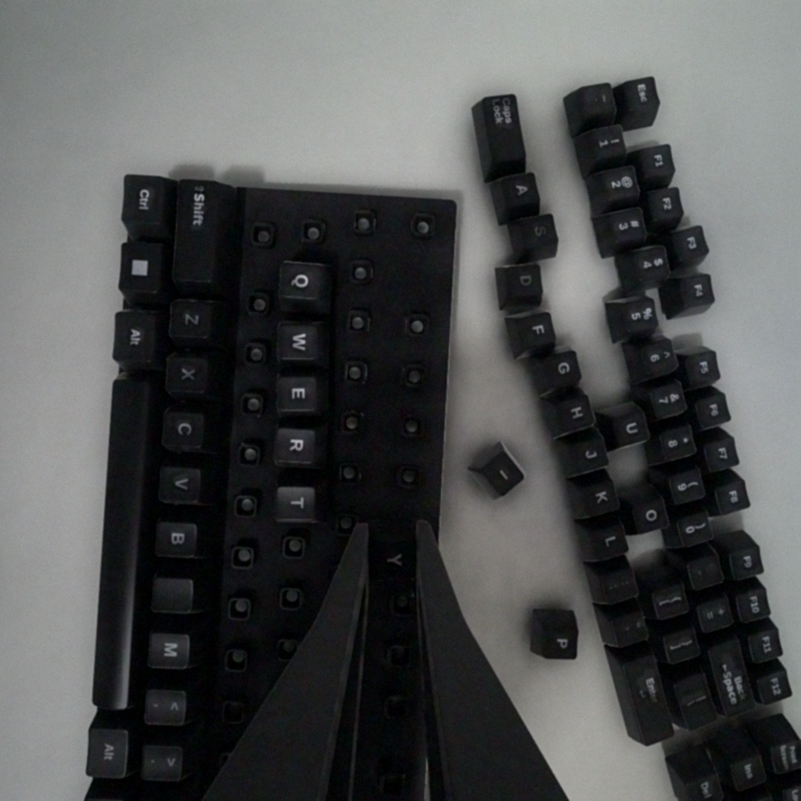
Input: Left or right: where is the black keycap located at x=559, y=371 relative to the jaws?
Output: Confirmed: right.
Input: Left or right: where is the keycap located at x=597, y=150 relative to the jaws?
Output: Confirmed: right.
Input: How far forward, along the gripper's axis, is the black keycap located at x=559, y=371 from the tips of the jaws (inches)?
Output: 2.5 inches more.
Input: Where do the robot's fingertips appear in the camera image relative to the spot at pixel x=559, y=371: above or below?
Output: The robot's fingertips appear below the spot at pixel x=559, y=371 in the camera image.
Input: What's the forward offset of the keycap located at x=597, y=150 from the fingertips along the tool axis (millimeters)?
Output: Looks like 127 millimeters.
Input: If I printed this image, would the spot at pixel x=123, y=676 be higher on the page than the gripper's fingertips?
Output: No.
